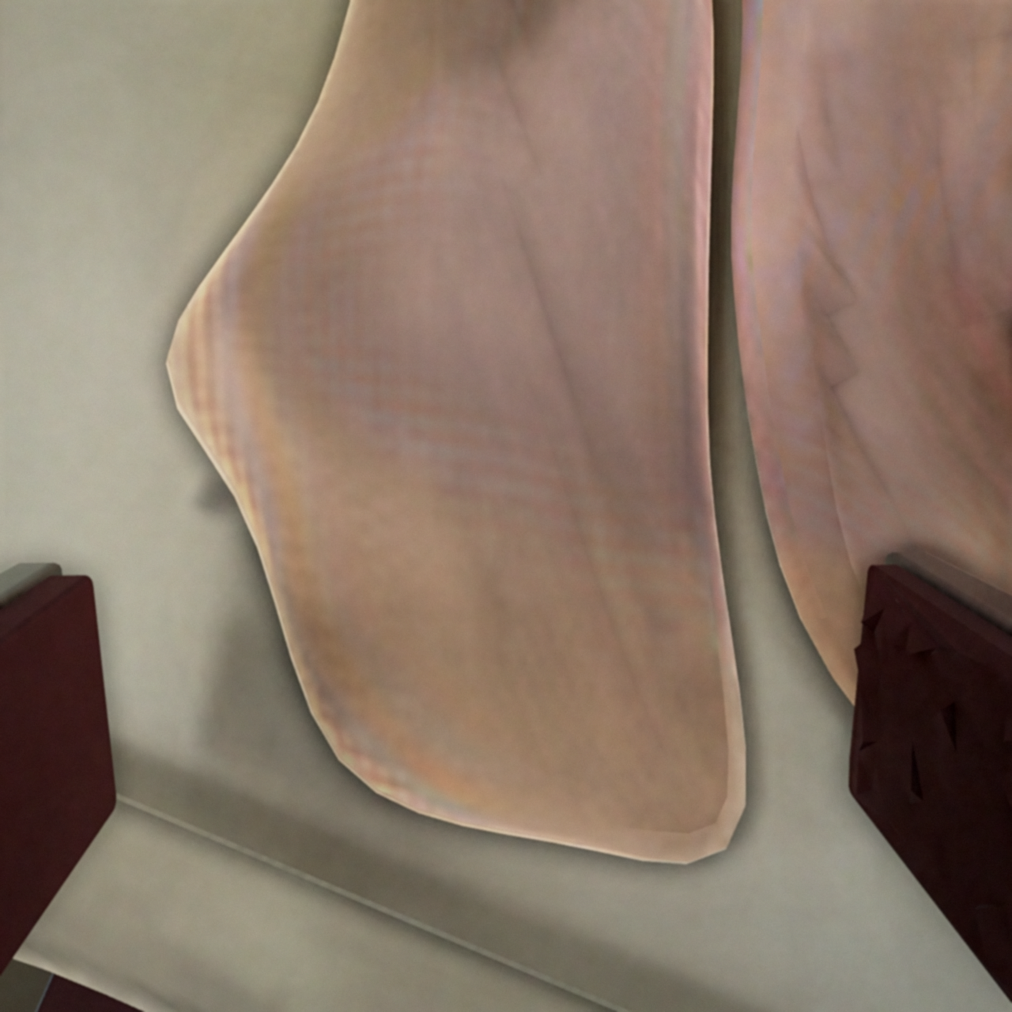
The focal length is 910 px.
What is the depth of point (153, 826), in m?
0.102
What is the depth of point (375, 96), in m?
0.084
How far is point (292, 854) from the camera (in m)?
0.095
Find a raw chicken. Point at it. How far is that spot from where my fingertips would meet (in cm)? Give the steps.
Where the fingertips would meet: pixel (482, 685), depth ≈ 7.8 cm
Raw chicken: pixel (422, 426), depth ≈ 7.6 cm
Ahead = object depth - fingertip depth = 7.6 - 7.8 = -0.2 cm
Right of the fingertips ≈ -0.5 cm
Down from the fingertips ≈ -2.2 cm
Total distance = √(ahead² + right² + down²) = √((-0.2)² + (-0.5)² + (-2.2)²) = 2.3 cm
